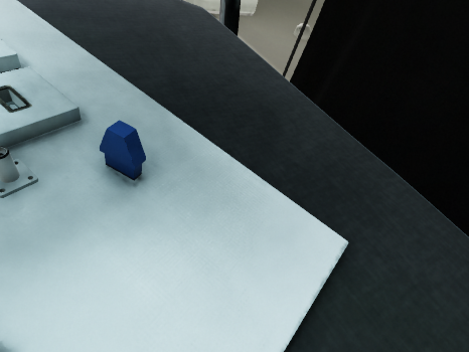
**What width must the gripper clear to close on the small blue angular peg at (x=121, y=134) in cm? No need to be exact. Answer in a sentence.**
The span of the small blue angular peg at (x=121, y=134) from edge to edge is 2 centimeters.

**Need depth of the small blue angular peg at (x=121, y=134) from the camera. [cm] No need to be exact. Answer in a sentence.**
In this image, the depth of the small blue angular peg at (x=121, y=134) is roughly 13 centimeters.

